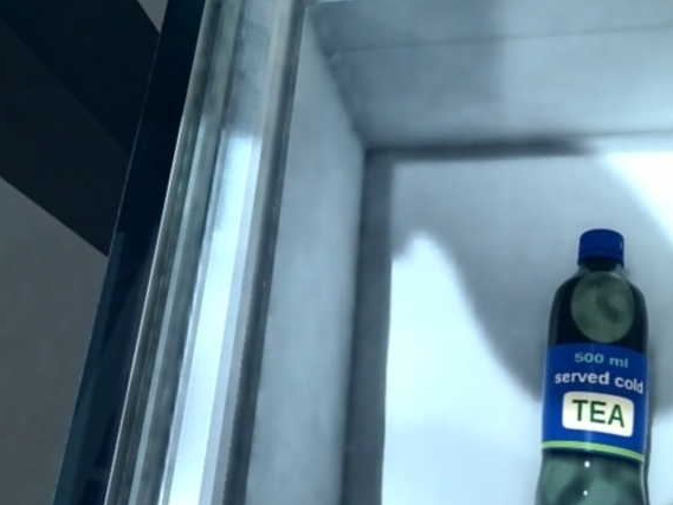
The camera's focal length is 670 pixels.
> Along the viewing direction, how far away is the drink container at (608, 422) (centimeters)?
37.5 cm
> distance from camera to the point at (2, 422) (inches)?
48.1 in
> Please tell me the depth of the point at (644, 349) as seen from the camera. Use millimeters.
400 mm
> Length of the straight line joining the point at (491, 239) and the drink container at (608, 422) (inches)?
6.9 in
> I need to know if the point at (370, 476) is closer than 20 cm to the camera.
no
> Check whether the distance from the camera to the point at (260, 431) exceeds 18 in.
no
